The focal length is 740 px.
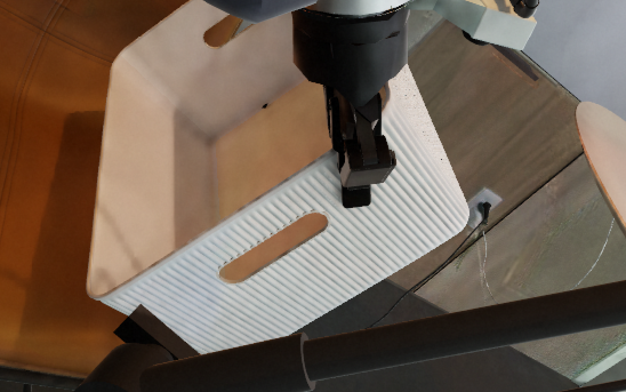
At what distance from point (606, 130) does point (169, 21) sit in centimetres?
80.0

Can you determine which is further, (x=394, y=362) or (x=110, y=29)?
(x=110, y=29)

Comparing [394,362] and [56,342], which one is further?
[56,342]

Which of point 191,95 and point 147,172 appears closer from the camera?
point 147,172

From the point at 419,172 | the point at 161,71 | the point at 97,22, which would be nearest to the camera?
the point at 419,172

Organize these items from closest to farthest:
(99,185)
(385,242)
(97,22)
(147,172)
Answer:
1. (385,242)
2. (99,185)
3. (147,172)
4. (97,22)

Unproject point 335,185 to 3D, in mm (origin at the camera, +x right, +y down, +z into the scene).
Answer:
(17, -8, 554)

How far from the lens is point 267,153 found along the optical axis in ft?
2.842

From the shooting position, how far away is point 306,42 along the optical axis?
1.479 feet

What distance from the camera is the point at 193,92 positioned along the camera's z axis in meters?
0.912

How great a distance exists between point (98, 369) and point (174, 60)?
2.133ft

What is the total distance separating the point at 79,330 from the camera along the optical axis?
0.725 m

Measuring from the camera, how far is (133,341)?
0.307 meters

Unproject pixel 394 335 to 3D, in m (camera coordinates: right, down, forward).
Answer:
(0.029, 0.049, 0.258)

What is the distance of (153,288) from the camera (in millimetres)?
597

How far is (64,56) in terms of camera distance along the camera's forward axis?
947mm

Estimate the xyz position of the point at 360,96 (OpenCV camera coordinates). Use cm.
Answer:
(3.0, -6.3, 46.0)

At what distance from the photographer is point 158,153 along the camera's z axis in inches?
32.77

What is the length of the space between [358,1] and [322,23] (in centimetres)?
3.1

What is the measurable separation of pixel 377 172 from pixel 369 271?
0.567ft

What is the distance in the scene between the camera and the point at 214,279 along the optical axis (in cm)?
60.1

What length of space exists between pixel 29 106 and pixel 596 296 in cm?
79.5

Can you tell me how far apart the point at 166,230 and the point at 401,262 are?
253mm
